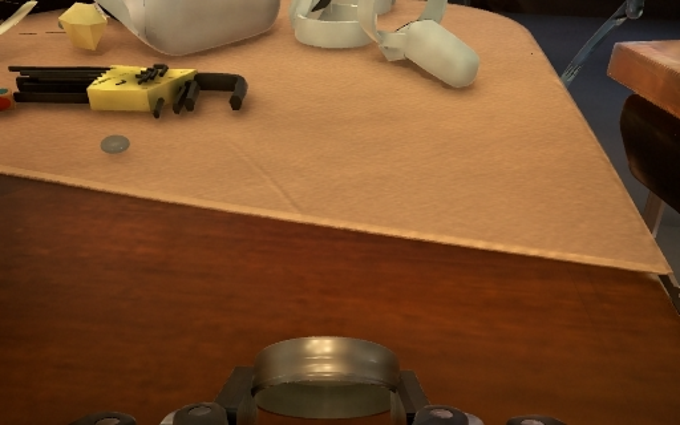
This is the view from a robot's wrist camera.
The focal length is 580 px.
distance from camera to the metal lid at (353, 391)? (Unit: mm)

185 millimeters

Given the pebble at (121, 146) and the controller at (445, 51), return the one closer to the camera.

the pebble

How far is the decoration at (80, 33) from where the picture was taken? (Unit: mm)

561 millimeters

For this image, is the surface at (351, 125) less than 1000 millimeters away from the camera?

yes

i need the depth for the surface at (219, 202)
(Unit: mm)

344 millimeters

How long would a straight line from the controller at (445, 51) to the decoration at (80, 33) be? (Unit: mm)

351 millimeters

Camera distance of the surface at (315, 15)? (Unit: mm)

655 millimeters

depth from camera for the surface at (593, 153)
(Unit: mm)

414 millimeters

